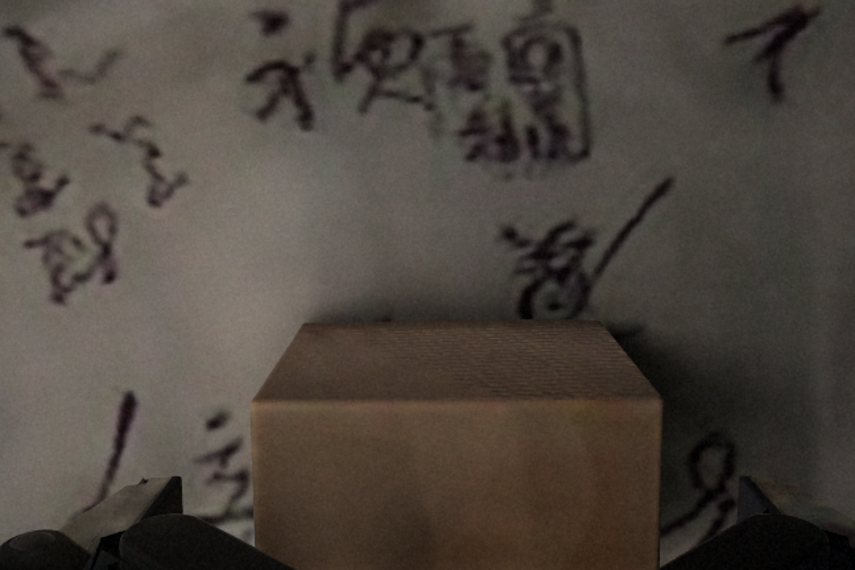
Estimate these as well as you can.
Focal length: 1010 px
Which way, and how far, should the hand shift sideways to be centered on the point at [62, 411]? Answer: Left by 8.0 cm
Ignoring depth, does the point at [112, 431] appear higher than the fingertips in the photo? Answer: Yes
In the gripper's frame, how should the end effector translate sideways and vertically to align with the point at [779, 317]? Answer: Right by 6.4 cm and up by 2.9 cm
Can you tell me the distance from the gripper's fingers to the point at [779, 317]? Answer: 7.3 cm
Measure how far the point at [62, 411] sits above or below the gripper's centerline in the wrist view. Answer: Up by 1.0 cm
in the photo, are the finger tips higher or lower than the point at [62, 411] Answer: Lower
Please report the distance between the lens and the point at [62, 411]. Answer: 20.5 cm
